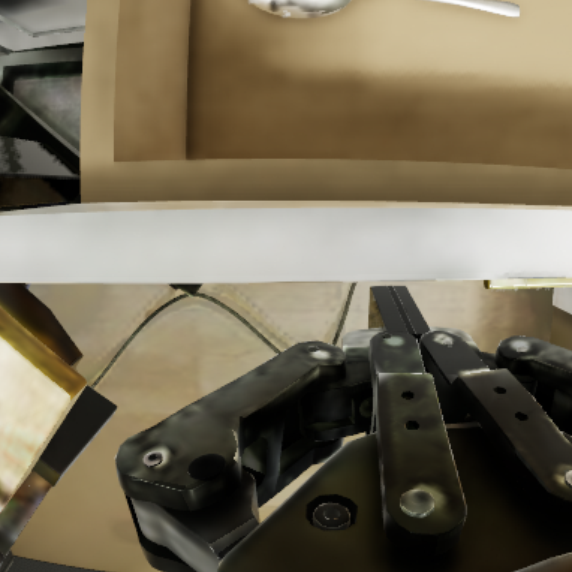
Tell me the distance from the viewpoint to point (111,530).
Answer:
1.167 m
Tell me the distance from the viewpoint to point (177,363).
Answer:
1.066 m
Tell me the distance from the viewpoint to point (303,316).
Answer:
1.042 m
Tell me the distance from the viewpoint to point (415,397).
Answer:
0.093 m
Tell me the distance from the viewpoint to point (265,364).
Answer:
0.112 m
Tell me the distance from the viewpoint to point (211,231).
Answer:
0.126 m
